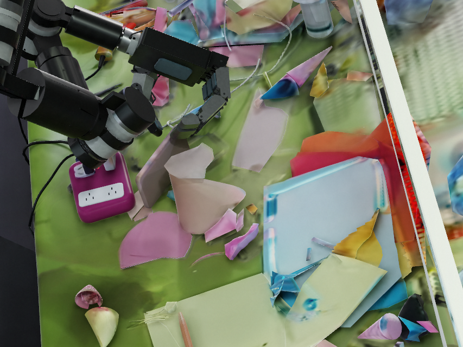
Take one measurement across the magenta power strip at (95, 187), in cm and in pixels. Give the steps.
Actual size ≈ 10.2 cm
Opposite edges: (73, 193), (130, 178)
Apparent size = √((130 − 73)² + (193 − 178)²) = 59 px
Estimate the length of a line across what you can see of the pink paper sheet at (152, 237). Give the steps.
Actual size ≈ 11.1 cm
Opposite edges: (121, 243), (185, 231)
Apparent size = √((185 − 121)² + (243 − 231)²) = 65 px
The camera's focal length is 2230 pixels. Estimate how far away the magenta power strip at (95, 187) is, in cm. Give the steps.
Depth = focal length × actual size / apparent size = 2230 × 10.2 / 59 = 385.5 cm
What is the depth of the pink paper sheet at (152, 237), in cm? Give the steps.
Depth = focal length × actual size / apparent size = 2230 × 11.1 / 65 = 380.8 cm
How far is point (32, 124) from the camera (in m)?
4.07
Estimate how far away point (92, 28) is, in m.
3.77
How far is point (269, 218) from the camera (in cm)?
373.7
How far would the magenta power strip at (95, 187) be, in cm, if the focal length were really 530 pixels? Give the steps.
Depth = focal length × actual size / apparent size = 530 × 10.2 / 59 = 91.6 cm
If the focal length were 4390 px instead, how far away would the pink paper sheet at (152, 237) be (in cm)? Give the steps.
Depth = focal length × actual size / apparent size = 4390 × 11.1 / 65 = 749.7 cm
